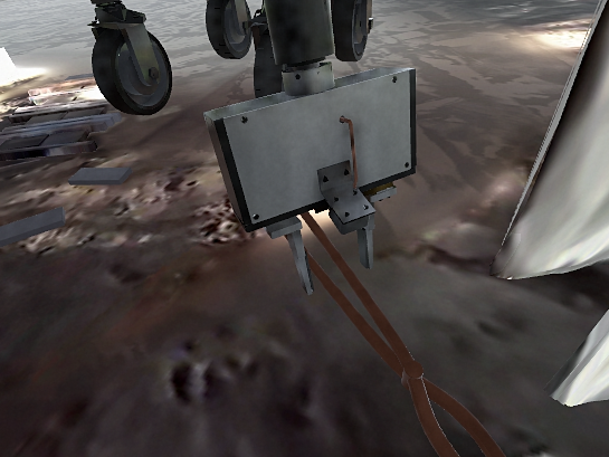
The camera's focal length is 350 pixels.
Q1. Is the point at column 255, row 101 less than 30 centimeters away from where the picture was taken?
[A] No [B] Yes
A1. B

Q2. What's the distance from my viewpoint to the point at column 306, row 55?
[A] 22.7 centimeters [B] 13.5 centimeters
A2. A

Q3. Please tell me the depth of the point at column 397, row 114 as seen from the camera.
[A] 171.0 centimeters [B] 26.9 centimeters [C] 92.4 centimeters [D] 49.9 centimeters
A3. B

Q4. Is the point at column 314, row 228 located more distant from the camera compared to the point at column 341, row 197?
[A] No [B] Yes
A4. B

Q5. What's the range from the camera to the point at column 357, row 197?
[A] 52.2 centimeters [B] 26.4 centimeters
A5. B

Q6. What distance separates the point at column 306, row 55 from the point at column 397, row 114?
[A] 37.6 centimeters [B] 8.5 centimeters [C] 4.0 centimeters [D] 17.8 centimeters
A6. B

